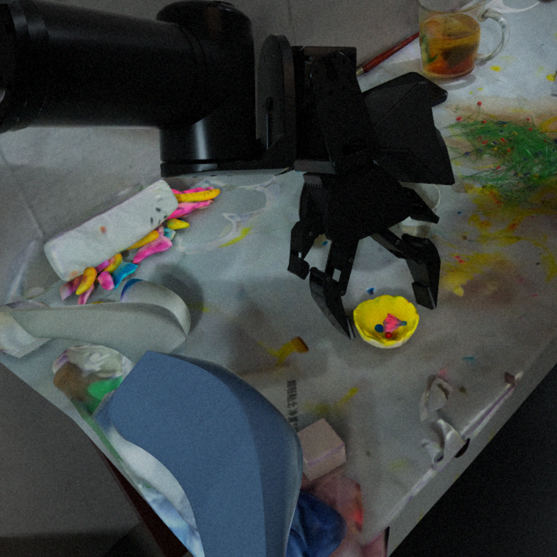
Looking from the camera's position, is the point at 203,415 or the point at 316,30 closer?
the point at 203,415

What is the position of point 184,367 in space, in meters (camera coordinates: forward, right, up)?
(0.444, -0.065, -0.061)

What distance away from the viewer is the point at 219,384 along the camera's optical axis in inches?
17.09

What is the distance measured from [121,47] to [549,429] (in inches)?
27.18

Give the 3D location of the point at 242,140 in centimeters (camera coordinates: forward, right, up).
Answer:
(48.9, -2.8, 10.5)

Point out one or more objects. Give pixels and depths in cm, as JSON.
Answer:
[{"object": "white elongated block", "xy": [108, 237], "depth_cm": 69.1}, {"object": "scalloped bowl", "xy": [381, 309], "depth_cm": 61.7}]

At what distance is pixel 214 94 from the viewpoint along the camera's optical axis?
1.516ft

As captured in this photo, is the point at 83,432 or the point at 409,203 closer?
the point at 409,203

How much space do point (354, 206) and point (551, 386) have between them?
0.490 meters

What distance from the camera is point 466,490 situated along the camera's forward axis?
783mm

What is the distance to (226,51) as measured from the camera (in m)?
0.469

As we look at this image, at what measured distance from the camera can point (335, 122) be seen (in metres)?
0.499

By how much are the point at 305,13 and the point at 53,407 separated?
59.1cm

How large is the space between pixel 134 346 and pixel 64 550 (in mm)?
651

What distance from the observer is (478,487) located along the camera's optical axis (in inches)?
30.86

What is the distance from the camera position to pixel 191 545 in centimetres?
47.6

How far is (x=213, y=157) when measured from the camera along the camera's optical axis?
480mm

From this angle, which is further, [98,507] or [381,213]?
[98,507]
